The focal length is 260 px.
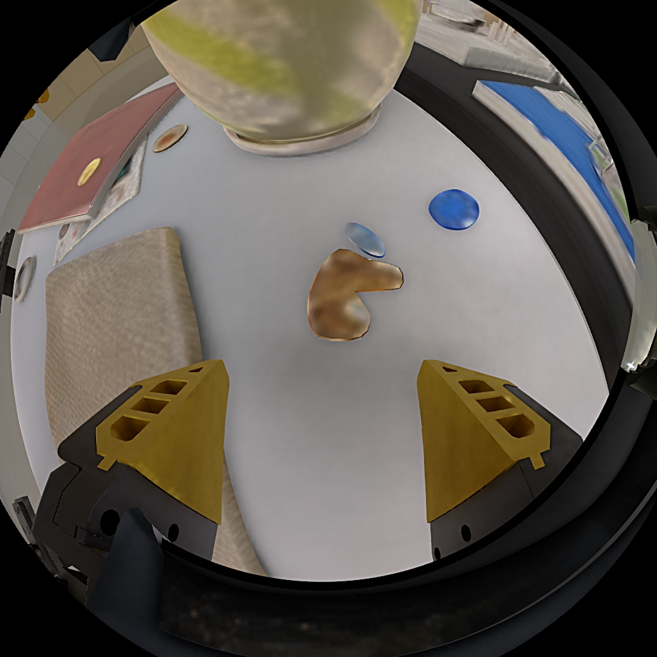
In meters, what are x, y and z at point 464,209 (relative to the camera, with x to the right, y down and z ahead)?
(0.094, -0.083, 0.147)

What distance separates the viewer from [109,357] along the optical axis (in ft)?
0.382

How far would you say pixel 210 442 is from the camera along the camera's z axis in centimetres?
7.6

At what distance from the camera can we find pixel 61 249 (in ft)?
0.561

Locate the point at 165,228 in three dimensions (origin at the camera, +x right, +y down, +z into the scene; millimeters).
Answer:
(-120, -74, 151)

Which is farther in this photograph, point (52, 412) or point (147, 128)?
point (147, 128)

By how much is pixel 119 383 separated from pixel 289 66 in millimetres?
197

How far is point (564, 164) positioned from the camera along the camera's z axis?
167 mm

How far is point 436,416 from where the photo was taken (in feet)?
0.264

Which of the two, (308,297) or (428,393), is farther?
(308,297)

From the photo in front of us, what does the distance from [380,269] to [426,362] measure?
68mm

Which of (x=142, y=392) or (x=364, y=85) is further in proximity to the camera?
(x=364, y=85)

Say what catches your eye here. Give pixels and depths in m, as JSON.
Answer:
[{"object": "colourful sticker sheet", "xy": [117, 198], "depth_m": 0.173}, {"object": "round beige orange disc", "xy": [181, 129], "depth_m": 0.184}, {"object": "large red book", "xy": [124, 132], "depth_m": 0.184}, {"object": "blue-grey oval disc", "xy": [355, 229], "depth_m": 0.147}]

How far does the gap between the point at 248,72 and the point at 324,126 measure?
69 mm

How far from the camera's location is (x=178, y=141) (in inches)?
7.15

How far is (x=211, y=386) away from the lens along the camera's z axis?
0.270 ft

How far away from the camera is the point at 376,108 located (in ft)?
0.505

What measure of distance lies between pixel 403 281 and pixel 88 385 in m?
0.224
